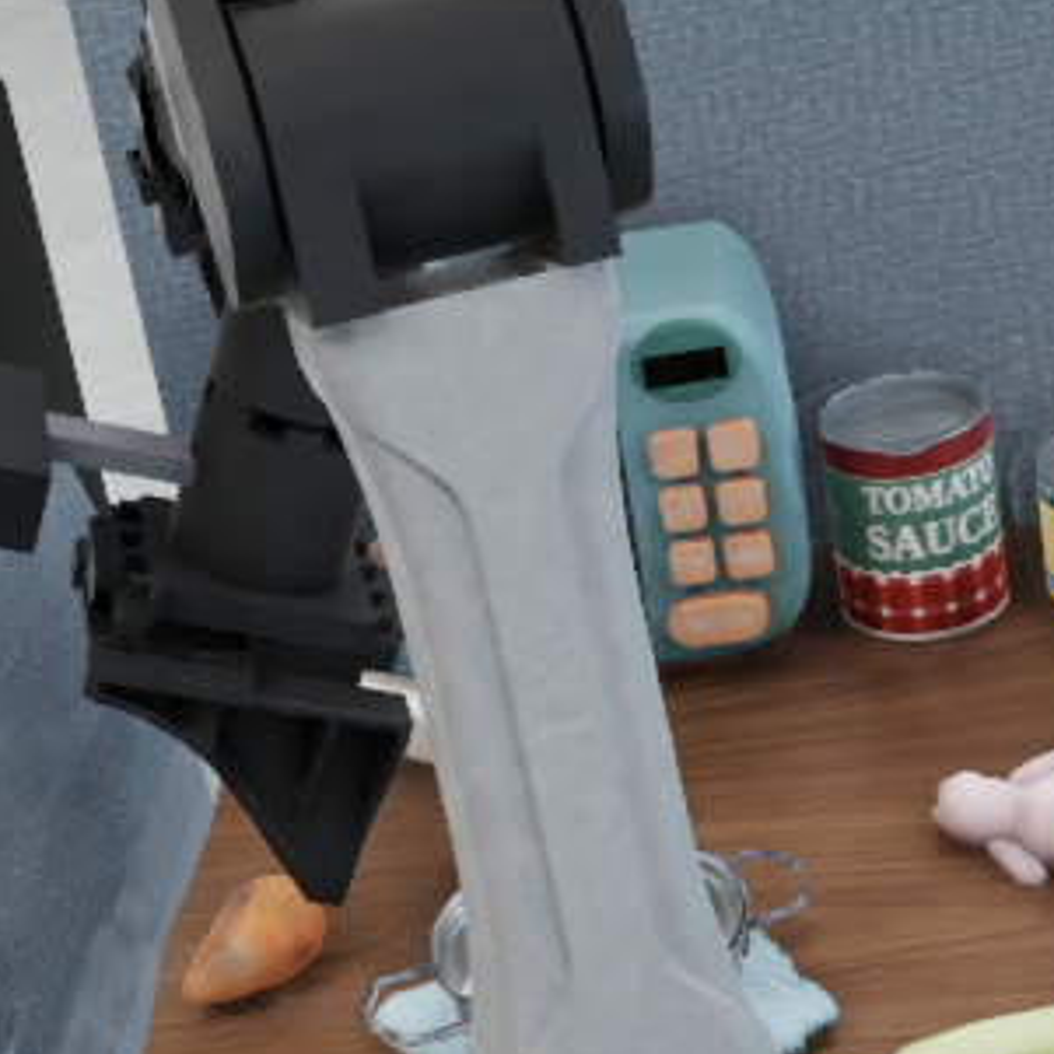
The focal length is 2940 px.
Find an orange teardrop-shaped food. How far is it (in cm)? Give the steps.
Pixel: (246, 926)
Opposite edges: (217, 917), (279, 980)
Apparent size = √((279 - 217)² + (980 - 917)²) = 88 px
Physical size ≈ 2.9 cm
Depth = focal length × physical size / apparent size = 2940 × 2.9 / 88 = 96.9 cm
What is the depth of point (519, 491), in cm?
60.9
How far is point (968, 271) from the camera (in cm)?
117.3
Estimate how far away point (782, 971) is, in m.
0.924
